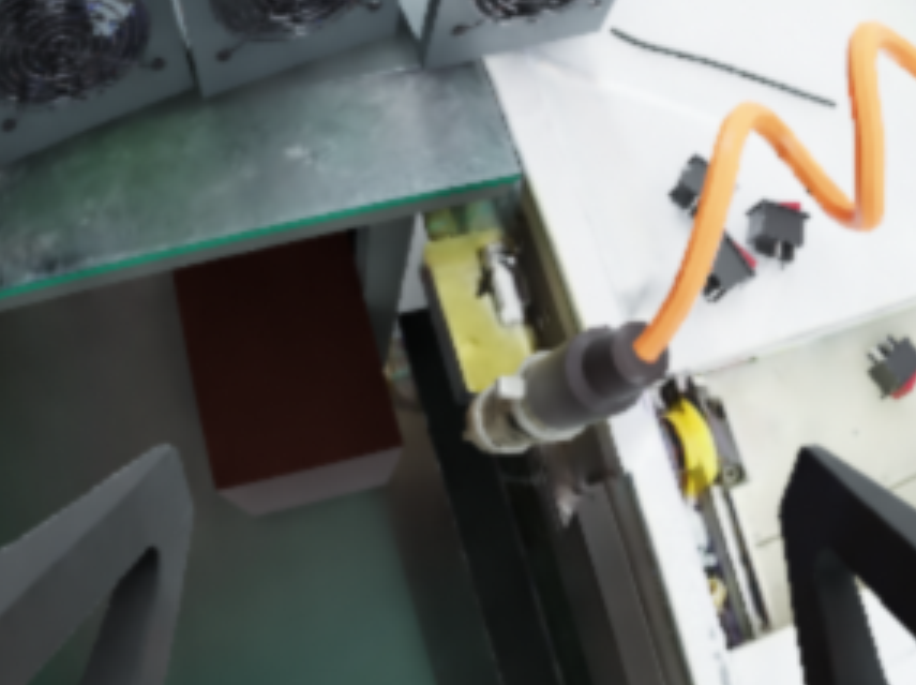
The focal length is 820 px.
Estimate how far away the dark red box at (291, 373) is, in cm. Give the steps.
Actual size ≈ 18.9 cm
Edges: (196, 396), (378, 354)
Apparent size = √((378 - 196)² + (396 - 354)²) = 187 px
Depth = focal length · actual size / apparent size = 820 · 18.9 / 187 = 82.9 cm
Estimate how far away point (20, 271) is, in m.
0.381
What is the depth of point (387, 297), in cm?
86.7
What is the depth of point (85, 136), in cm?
40.9
